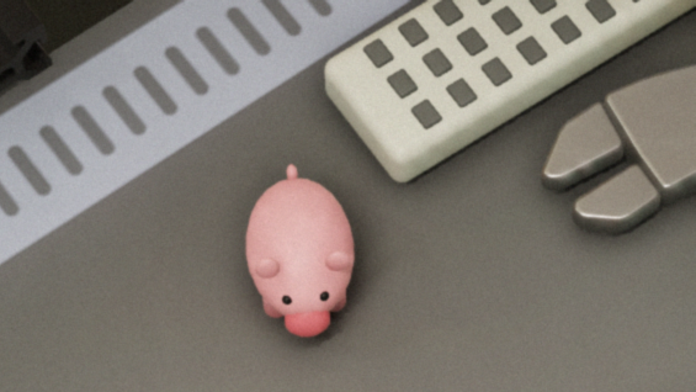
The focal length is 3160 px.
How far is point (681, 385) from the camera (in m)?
0.869
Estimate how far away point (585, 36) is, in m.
0.896
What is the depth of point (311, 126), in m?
0.909
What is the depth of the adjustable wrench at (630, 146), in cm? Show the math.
Physical size: about 3.5 cm
Endpoints: (604, 99), (664, 207)
Apparent size = sqrt((664 - 604)^2 + (207 - 99)^2) = 124 px
Distance = focal length * physical size / apparent size = 3160 * 3.5 / 124 = 89.2 cm
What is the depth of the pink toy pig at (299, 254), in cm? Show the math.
Physical size: about 3.4 cm
Endpoints: (263, 303), (338, 203)
Apparent size = sqrt((338 - 263)^2 + (303 - 203)^2) = 125 px
Distance = focal length * physical size / apparent size = 3160 * 3.4 / 125 = 86.0 cm
